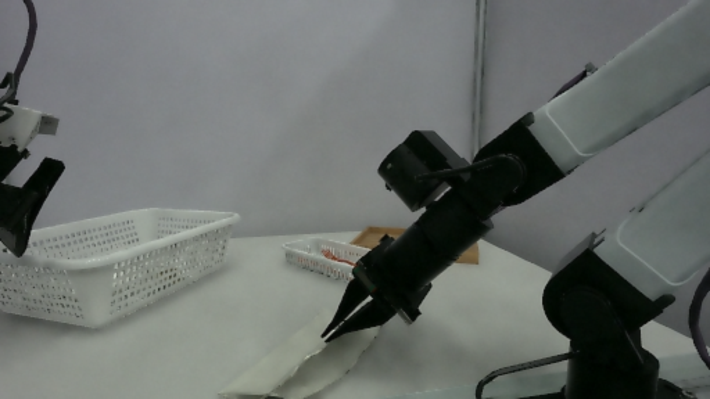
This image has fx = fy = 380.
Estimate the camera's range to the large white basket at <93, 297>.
about 19.6 inches
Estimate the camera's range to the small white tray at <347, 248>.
about 31.2 inches
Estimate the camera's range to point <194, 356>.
about 17.9 inches
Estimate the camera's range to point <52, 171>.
about 17.9 inches
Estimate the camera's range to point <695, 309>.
about 12.4 inches
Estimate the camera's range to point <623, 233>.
about 11.2 inches
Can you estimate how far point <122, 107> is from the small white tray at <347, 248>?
about 25.6 inches
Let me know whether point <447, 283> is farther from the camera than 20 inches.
yes
